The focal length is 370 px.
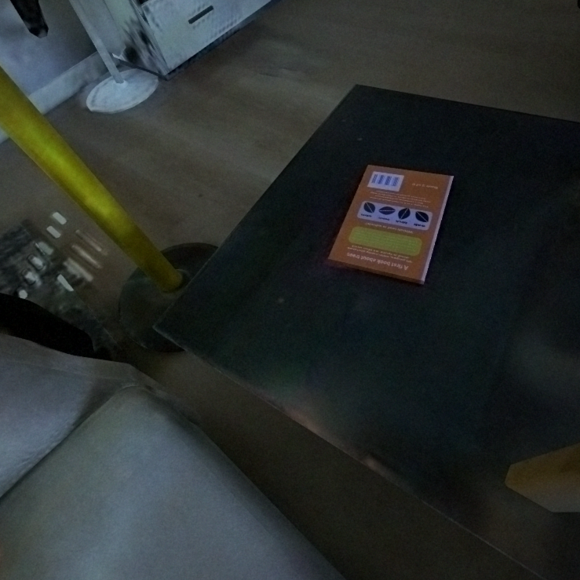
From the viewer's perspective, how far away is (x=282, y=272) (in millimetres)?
523

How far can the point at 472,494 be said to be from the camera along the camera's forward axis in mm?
352

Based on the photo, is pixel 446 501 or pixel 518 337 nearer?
pixel 446 501

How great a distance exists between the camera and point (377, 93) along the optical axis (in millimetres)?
703

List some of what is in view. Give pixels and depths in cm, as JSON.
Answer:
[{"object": "book", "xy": [404, 198], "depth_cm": 54.2}]

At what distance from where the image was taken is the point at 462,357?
1.377 ft

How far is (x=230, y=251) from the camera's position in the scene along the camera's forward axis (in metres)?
0.560

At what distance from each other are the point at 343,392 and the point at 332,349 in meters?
0.054

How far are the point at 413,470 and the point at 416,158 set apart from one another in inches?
18.23

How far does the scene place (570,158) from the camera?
21.36 inches

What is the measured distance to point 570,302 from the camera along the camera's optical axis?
43.2 centimetres

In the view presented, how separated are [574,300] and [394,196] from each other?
10.24 inches

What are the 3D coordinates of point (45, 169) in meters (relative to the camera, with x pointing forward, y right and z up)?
(0.636, -0.430, 0.211)

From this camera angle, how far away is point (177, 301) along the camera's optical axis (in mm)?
527

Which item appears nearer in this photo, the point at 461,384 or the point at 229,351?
the point at 461,384

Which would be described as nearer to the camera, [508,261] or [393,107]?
[508,261]

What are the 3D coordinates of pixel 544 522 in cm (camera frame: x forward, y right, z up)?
(33.3, 22.9, -21.0)

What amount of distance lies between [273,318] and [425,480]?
250 mm
